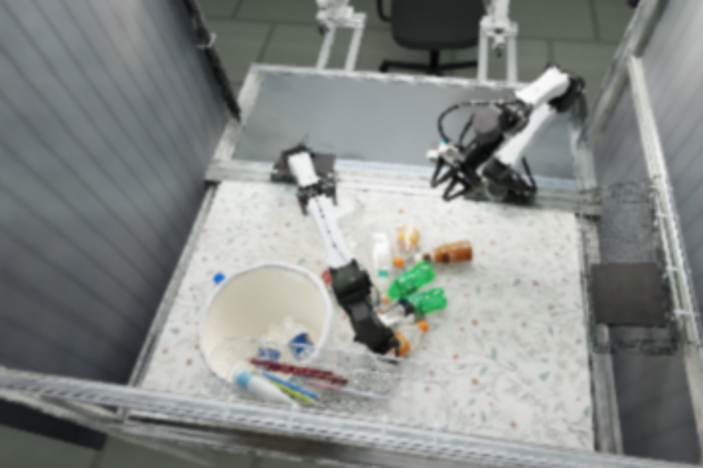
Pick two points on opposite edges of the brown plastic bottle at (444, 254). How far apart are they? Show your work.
Physical size ≈ 13.7 cm
Edges: (422, 260), (471, 249)
Size in the image = √((471 − 422)² + (260 − 249)²) = 50 px
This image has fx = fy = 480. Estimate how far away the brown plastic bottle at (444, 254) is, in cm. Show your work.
Distance = focal length × physical size / size in the image = 480 × 13.7 / 50 = 131.5 cm
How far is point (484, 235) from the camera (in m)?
1.40
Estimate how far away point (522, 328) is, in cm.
124.9
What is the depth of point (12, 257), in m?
0.84
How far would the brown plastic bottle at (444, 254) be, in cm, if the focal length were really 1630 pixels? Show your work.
Distance = focal length × physical size / size in the image = 1630 × 13.7 / 50 = 446.6 cm
